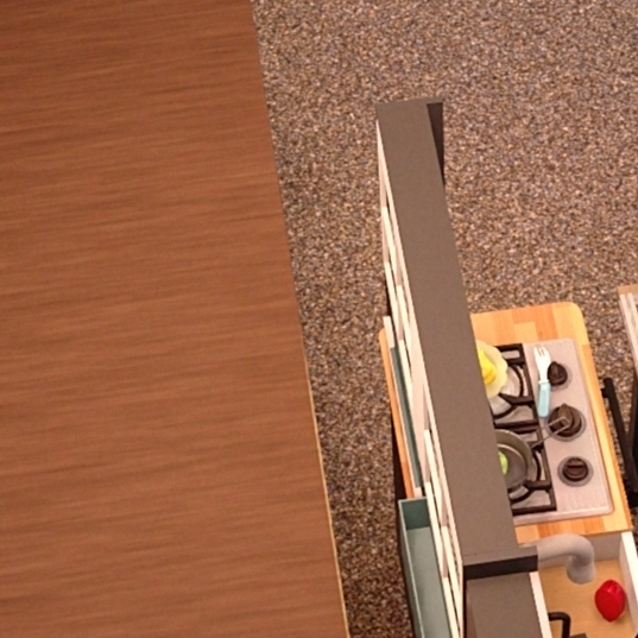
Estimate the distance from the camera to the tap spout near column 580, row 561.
298 cm
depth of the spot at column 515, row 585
263 cm
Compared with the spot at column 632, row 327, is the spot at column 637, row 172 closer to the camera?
nope
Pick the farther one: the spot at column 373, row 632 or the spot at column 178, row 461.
the spot at column 373, row 632
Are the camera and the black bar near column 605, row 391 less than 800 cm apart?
yep
